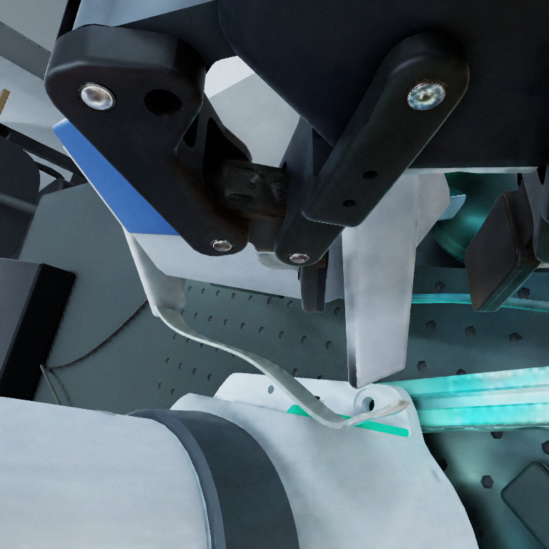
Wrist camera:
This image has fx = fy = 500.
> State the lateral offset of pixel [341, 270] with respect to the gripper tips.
It's 15 mm left.
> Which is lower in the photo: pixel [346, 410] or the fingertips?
In the photo, pixel [346, 410] appears lower than the fingertips.
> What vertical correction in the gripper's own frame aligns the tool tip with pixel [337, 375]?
Shift 23 mm up.
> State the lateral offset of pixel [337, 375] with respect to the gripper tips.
It's 6 mm left.
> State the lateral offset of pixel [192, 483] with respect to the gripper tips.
It's 66 mm left.
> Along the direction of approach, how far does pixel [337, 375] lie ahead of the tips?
190 mm in the pointing direction.
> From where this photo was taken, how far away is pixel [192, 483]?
Roughly 156 mm.
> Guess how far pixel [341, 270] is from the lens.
It's 189 mm away.
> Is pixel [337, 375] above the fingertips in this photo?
No.
